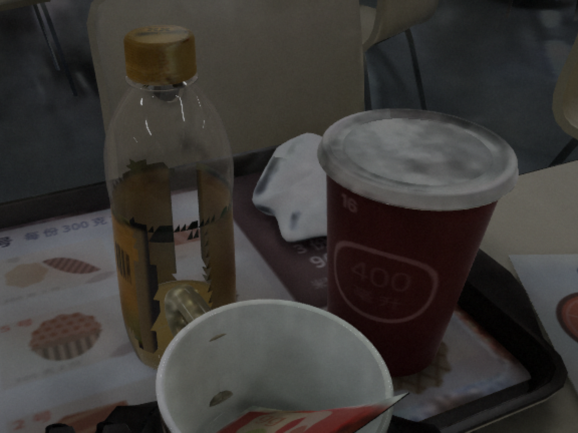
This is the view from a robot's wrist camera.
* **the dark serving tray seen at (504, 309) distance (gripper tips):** 187 mm
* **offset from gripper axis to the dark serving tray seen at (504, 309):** 134 mm right, then 22 mm up
